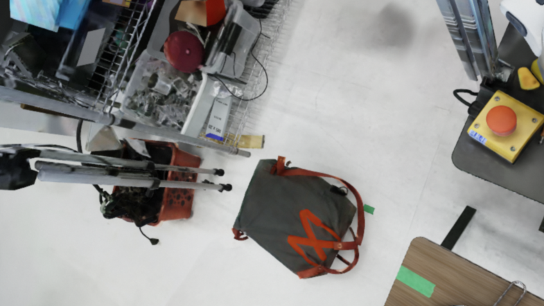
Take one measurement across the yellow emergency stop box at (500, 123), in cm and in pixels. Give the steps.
Real size ≈ 8.0 cm
Edge pixels: (486, 147), (516, 99)
Apparent size = √((516 - 486)² + (147 - 99)²) = 57 px
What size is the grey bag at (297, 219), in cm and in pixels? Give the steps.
Real size ≈ 43.9 cm
Edge pixels: (243, 198), (360, 244)
Apparent size = √((360 - 243)² + (244 - 198)²) = 126 px
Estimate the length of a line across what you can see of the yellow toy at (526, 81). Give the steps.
Real size ≈ 3.8 cm
Edge pixels: (518, 70), (533, 89)
Apparent size = √((533 - 518)² + (89 - 70)²) = 24 px
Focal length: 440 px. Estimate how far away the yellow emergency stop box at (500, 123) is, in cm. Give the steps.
Distance from the camera = focal length × real size / apparent size = 440 × 8.0 / 57 = 61.8 cm
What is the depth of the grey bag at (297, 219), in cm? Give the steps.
Distance from the camera = focal length × real size / apparent size = 440 × 43.9 / 126 = 153.3 cm
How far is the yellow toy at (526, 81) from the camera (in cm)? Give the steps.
Distance from the camera = focal length × real size / apparent size = 440 × 3.8 / 24 = 69.7 cm
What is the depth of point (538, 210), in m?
1.27
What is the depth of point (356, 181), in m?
1.54
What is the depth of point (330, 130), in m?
1.64
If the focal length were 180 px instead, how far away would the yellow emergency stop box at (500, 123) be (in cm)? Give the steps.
Distance from the camera = focal length × real size / apparent size = 180 × 8.0 / 57 = 25.3 cm
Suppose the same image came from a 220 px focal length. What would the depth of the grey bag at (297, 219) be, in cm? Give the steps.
Distance from the camera = focal length × real size / apparent size = 220 × 43.9 / 126 = 76.7 cm
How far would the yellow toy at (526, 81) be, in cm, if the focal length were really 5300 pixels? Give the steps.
Distance from the camera = focal length × real size / apparent size = 5300 × 3.8 / 24 = 839.2 cm
